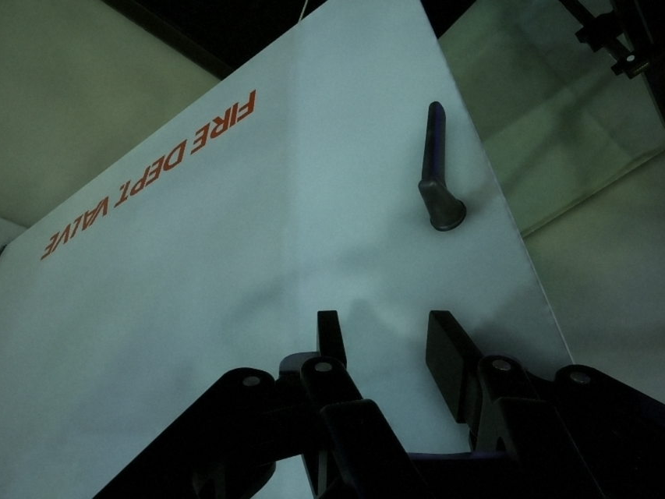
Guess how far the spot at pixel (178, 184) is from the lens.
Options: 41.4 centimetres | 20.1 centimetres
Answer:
41.4 centimetres
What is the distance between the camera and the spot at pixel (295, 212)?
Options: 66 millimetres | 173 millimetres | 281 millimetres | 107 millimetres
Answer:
281 millimetres
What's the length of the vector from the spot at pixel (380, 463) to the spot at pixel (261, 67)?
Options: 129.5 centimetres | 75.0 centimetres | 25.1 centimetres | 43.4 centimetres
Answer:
43.4 centimetres
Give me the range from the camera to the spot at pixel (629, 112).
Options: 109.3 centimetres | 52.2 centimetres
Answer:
109.3 centimetres
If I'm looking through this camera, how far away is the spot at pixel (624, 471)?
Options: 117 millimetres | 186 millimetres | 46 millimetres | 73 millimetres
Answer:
117 millimetres
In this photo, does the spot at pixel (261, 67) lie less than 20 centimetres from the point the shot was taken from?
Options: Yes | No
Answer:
No
